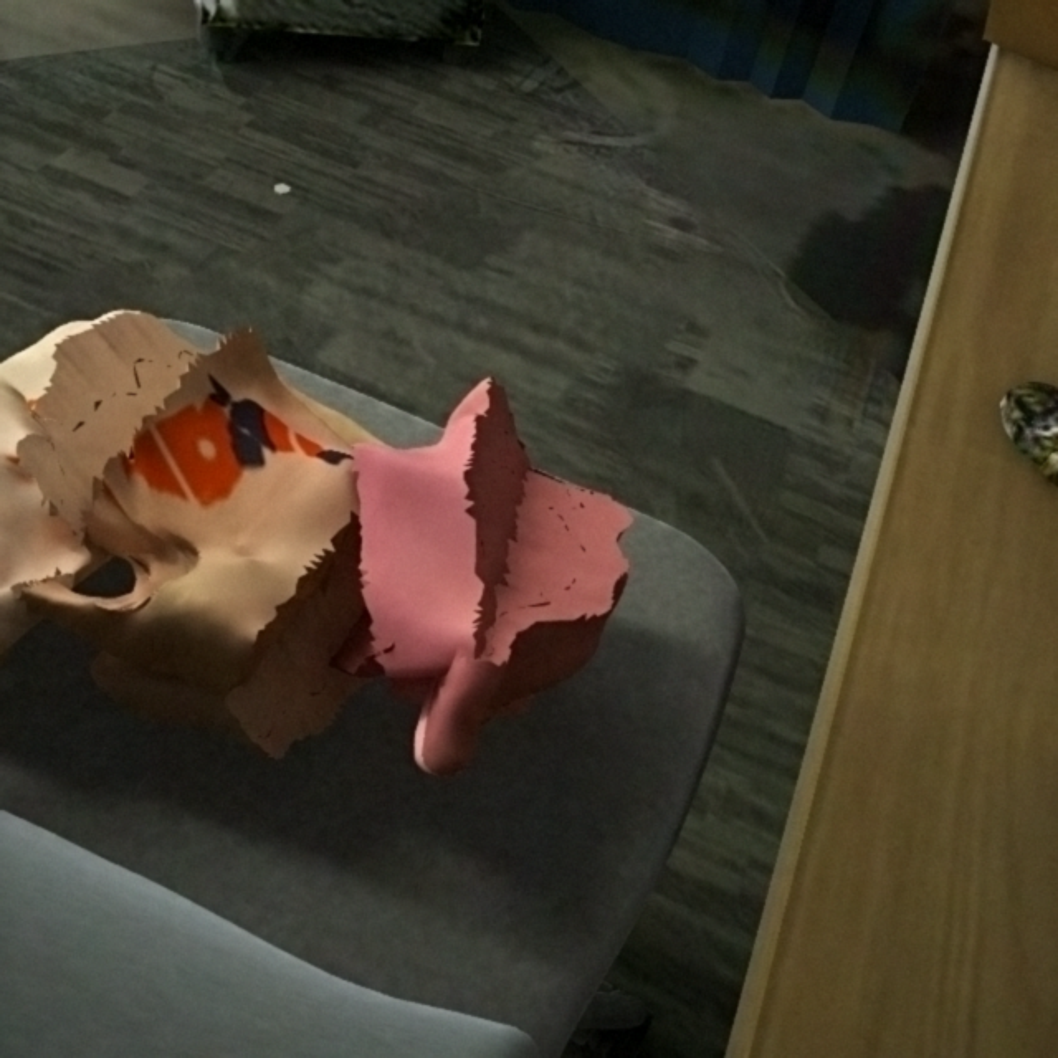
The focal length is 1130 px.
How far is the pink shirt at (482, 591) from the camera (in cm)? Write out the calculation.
Physical span ~ 14.4 cm
Edges: (352, 447), (562, 680)
Span in the image = sqrt((562 - 352)**2 + (680 - 447)**2) = 314 px
Distance = focal length * physical span / span in the image = 1130 * 14.4 / 314 = 51.8 cm
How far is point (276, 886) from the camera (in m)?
0.530
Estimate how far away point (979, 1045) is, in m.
0.401
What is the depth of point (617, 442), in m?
1.610
